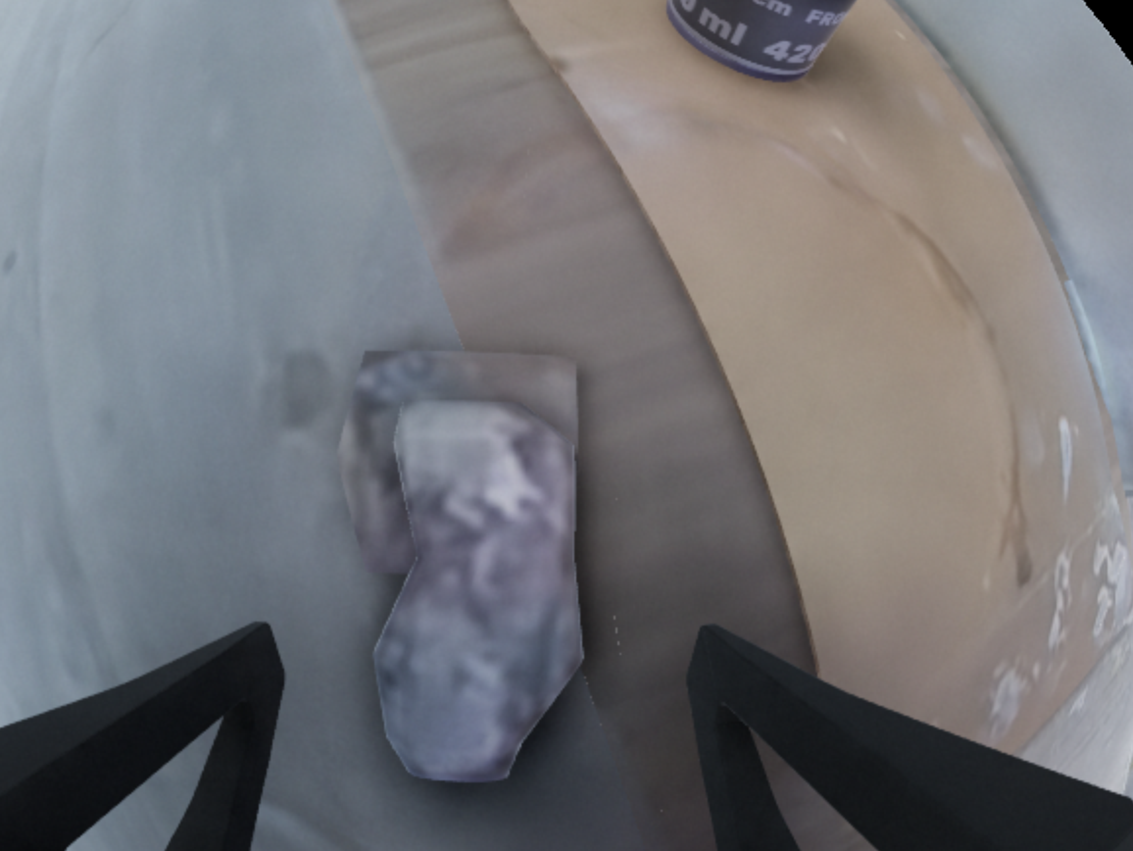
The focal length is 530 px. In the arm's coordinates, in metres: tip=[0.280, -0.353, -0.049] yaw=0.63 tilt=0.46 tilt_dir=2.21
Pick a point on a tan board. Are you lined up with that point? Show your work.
Tan board: pixel (928, 395)
Spot straight below the gripper: (487, 622)
Offset right in the image ≈ 0.148 m
Offset up in the image ≈ 0.063 m
Image right, in the arm's axes = (cos(yaw), sin(yaw)) = (cos(0.63), sin(0.63)) = (0.808, 0.589)
Image up, in the arm's axes = (-sin(yaw), cos(yaw)) = (-0.589, 0.808)
Move = offset right × image right + offset up × image up = 0.148 × (0.808, 0.589) + 0.063 × (-0.589, 0.808) = (0.082, 0.138) m
Goal = tip + move = (0.280, -0.353) + (0.082, 0.138) = (0.362, -0.215) m
Distance to move = √(0.082² + 0.138²) = 0.161 m
Lined up (within 0.02 m)? 0.161 ≥ 0.02, so no
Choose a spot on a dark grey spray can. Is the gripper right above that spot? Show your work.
Dark grey spray can: pixel (767, 8)
Spot straight below the gripper: (487, 622)
Offset right in the image ≈ 0.091 m
Offset up in the image ≈ 0.187 m
Image right, in the arm's axes = (cos(yaw), sin(yaw)) = (cos(0.63), sin(0.63)) = (0.808, 0.589)
Image up, in the arm's axes = (-sin(yaw), cos(yaw)) = (-0.589, 0.808)
Move = offset right × image right + offset up × image up = 0.091 × (0.808, 0.589) + 0.187 × (-0.589, 0.808) = (-0.037, 0.205) m
Goal = tip + move = (0.280, -0.353) + (-0.037, 0.205) = (0.243, -0.148) m
Distance to move = √((-0.037)² + 0.205²) = 0.208 m
Lined up (within 0.02 m)? 0.208 ≥ 0.02, so no
